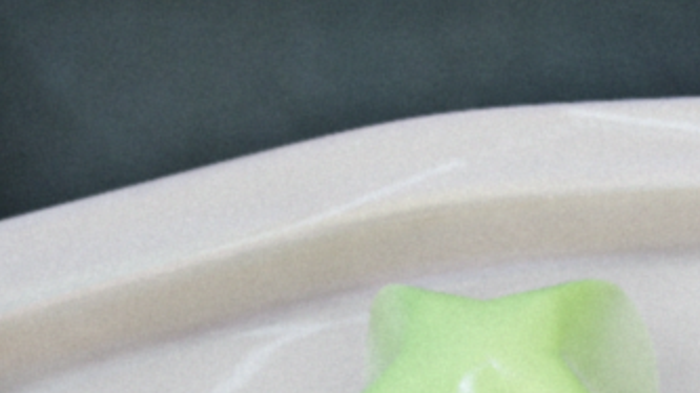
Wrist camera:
What's the depth of the point at (417, 49) in this frame (centimeters)? Answer in JSON.
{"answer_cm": 21.3}
What's the depth of the point at (40, 259) in this frame (centimeters)? Answer in JSON.
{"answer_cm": 19.4}
What's the depth of the point at (455, 114) in this frame (centimeters)? Answer in JSON.
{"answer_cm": 19.6}
